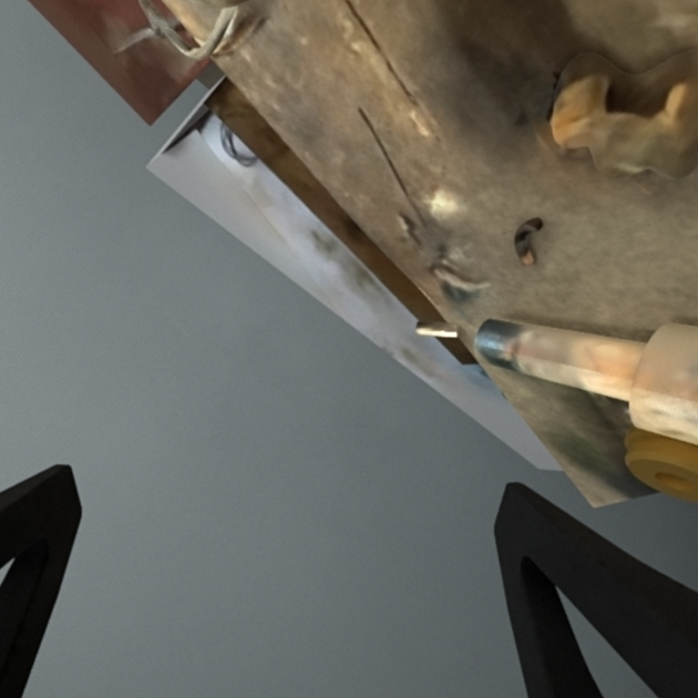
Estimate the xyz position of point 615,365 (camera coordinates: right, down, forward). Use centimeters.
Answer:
(28.0, 2.3, 59.6)

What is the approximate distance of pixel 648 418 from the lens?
559mm

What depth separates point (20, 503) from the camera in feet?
0.282

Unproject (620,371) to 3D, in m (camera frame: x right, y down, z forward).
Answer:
(0.284, 0.029, 0.590)

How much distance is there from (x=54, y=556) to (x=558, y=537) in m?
0.092

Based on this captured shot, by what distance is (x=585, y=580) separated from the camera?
0.264ft

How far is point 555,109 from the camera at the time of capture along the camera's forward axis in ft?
1.466

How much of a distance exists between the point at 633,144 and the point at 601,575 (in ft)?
1.366

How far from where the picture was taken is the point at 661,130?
40.3 centimetres

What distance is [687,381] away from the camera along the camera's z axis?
0.524 metres

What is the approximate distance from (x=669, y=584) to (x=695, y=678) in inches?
0.61

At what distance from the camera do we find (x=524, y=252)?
24.24 inches

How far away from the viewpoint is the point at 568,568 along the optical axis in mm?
85

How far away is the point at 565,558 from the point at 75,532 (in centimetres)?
9.4

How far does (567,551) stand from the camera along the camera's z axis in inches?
3.37

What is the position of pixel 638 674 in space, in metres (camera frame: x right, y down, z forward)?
(0.036, 0.042, 0.068)
